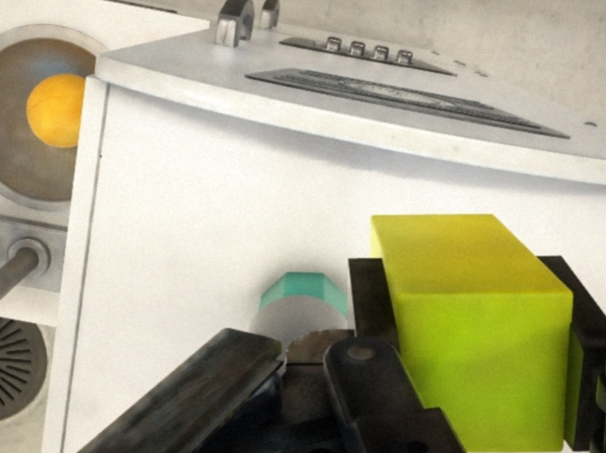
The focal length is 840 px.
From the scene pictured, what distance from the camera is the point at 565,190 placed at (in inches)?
13.79

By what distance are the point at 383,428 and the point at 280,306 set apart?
8.32 inches

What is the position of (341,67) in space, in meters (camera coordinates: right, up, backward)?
(0.023, 0.096, -0.502)

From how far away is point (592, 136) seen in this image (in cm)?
37.8

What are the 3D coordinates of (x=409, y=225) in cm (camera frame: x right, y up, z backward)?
(2.4, 0.0, -18.7)

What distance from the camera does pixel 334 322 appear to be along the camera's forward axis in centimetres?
30.4

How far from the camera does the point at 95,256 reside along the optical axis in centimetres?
36.1

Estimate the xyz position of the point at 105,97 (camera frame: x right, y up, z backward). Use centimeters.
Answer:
(-8.1, 5.3, -34.3)

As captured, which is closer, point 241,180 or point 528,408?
point 528,408

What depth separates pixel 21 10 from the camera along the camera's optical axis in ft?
2.303

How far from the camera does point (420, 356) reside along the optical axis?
0.142m

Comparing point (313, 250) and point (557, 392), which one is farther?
point (313, 250)

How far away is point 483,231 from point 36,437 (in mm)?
1258

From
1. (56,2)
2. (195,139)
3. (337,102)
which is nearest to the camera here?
(337,102)

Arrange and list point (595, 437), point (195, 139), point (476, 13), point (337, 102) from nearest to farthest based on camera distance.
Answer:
point (595, 437), point (337, 102), point (195, 139), point (476, 13)

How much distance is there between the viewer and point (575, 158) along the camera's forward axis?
0.302m

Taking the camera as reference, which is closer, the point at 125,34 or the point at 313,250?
the point at 313,250

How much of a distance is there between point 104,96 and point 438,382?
237mm

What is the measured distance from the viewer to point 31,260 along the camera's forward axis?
2.361ft

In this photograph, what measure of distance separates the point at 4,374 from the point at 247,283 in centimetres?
103.2

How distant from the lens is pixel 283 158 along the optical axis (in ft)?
1.144

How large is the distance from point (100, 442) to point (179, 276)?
264 millimetres

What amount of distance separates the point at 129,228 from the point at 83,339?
56 mm
